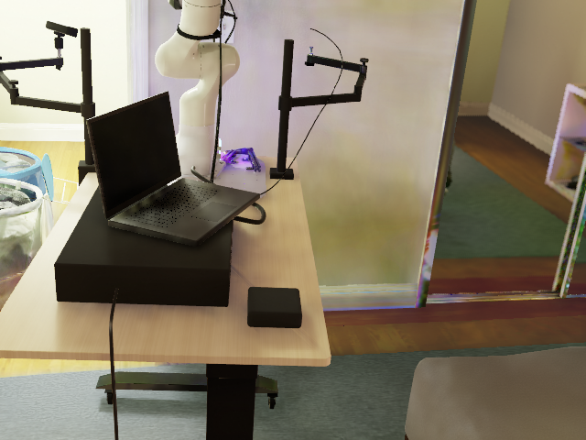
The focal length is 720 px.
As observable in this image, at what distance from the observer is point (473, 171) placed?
340.1cm

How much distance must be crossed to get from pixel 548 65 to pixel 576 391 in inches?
67.29

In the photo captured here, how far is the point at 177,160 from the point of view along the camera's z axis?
191.0 centimetres

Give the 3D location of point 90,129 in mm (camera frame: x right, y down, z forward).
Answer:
(-441, -196, 1576)

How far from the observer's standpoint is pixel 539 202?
11.615ft

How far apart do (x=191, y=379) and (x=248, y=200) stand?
1.16 meters

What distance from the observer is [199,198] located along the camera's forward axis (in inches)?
70.89

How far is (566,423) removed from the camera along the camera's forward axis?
6.359 feet

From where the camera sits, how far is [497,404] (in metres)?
2.00

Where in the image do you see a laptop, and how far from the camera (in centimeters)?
[135,133], 173.0 centimeters

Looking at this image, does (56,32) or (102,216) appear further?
(56,32)

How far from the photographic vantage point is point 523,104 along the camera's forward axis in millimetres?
3309

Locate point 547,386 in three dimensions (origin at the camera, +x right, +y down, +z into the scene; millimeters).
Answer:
(733, 480, 2091)

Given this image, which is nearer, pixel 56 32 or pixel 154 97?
pixel 154 97

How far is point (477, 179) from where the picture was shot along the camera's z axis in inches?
134.67

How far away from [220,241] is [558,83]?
2.27 metres

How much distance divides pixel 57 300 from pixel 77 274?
7.6cm

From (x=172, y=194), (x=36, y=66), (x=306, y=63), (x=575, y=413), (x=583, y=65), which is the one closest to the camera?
(x=172, y=194)
